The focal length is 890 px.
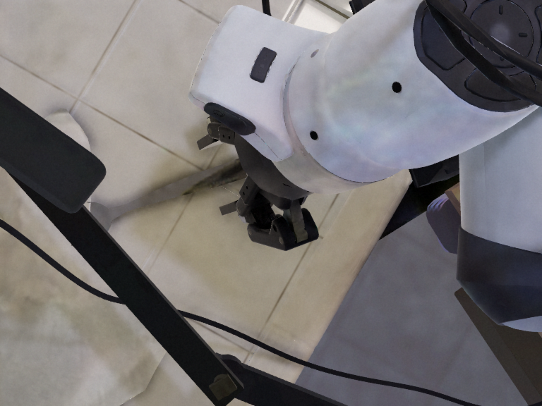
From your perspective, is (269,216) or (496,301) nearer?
(496,301)

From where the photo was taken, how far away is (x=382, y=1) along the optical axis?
1.391 feet

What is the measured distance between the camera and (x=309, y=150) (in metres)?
0.49

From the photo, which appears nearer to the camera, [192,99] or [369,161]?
[369,161]

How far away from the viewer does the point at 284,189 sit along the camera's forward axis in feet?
1.87

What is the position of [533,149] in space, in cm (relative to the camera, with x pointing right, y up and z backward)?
(13.2, 2.7, -45.0)

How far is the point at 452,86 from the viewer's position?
1.274 ft

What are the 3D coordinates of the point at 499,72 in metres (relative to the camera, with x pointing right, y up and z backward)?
(0.082, 0.047, -0.323)

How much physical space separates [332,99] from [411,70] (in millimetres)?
62

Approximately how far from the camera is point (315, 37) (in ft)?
1.70

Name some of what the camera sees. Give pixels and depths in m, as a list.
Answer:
- metal spoon [206, 178]: 0.727 m

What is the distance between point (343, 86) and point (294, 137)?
0.217 feet

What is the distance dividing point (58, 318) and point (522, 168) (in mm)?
406

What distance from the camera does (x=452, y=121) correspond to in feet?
1.31

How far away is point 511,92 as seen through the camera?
329 millimetres

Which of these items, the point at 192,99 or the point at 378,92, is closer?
the point at 378,92

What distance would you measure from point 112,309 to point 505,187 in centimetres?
36.9

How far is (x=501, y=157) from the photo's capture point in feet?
1.51
